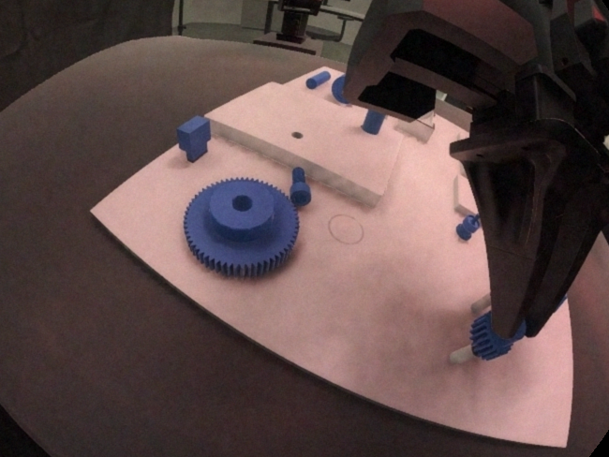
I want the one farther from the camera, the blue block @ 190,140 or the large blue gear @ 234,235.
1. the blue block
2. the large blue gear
1
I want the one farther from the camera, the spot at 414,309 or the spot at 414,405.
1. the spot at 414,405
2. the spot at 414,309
2
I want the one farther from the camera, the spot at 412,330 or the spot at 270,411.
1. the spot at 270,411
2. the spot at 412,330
2
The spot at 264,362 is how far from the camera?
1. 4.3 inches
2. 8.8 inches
1
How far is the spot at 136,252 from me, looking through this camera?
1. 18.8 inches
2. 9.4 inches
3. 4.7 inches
3
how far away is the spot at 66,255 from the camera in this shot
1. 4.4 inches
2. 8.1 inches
1
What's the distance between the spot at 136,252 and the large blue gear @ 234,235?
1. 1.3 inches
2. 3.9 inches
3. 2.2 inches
3
